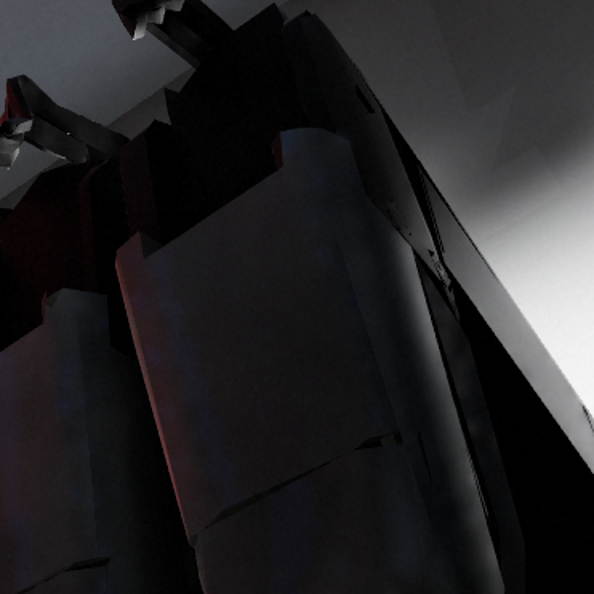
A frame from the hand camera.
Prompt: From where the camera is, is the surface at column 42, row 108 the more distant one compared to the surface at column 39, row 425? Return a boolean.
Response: true

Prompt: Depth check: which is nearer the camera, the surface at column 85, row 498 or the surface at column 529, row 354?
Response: the surface at column 85, row 498

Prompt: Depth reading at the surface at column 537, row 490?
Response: around 7.8 cm

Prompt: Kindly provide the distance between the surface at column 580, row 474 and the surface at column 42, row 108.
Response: around 5.9 cm

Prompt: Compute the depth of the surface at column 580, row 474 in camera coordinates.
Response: around 7.7 cm

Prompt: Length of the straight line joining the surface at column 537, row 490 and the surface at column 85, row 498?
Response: around 4.1 cm

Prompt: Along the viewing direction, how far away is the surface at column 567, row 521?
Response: around 8.0 cm

